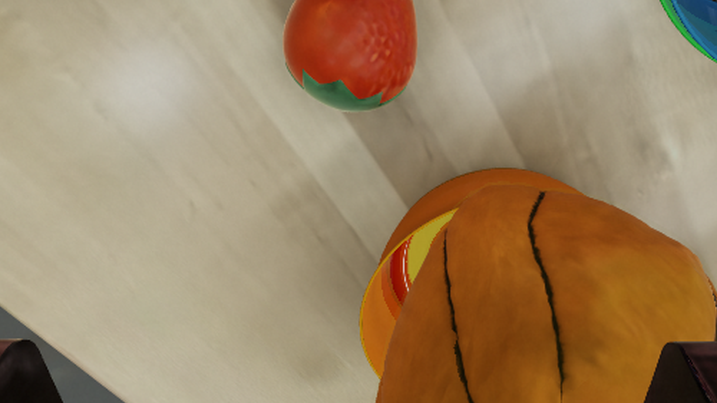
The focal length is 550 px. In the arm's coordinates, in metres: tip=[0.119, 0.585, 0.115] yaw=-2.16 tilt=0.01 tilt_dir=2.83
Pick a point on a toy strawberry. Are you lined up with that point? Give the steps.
Toy strawberry: at (333, 38)
Going straight down, the gripper lands at: (371, 102)
Error right in the picture ≈ -0.011 m
Error up in the picture ≈ 0.022 m
Picture right, in the arm's axes = (cos(yaw), sin(yaw)) = (cos(-2.16), sin(-2.16)) = (-0.556, -0.831)
Picture up, in the arm's axes = (-sin(yaw), cos(yaw)) = (0.831, -0.556)
Move = error right · picture right + error up · picture up = -0.011 · (-0.556, -0.831) + 0.022 · (0.831, -0.556) = (0.024, -0.003) m
Target = tip + move = (0.119, 0.585) + (0.024, -0.003) = (0.143, 0.582) m
Distance to move = √(0.024² + (-0.003)²) = 0.024 m
Lined up (within 0.02 m)? 0.024 ≥ 0.02, so no
